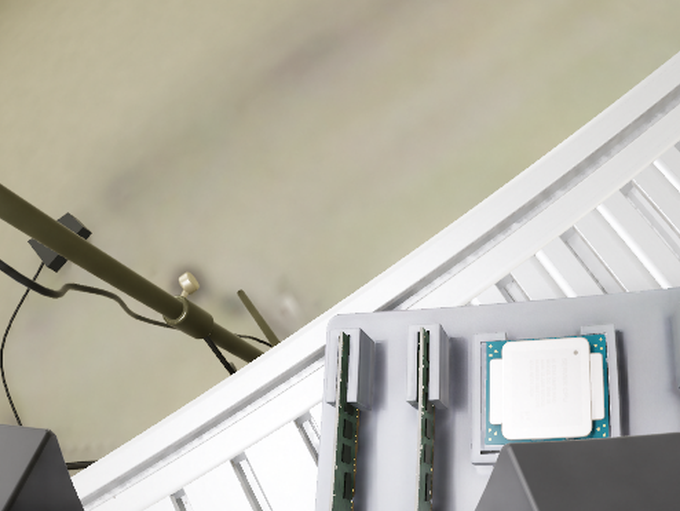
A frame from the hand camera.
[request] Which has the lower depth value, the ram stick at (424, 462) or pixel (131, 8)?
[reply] The ram stick at (424, 462).
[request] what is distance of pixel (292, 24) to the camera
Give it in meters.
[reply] ~1.46 meters.
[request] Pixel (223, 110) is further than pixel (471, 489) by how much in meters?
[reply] ~1.15 meters.
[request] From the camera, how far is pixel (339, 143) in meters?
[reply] ~1.30 meters.
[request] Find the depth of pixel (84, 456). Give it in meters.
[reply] ~1.22 meters.
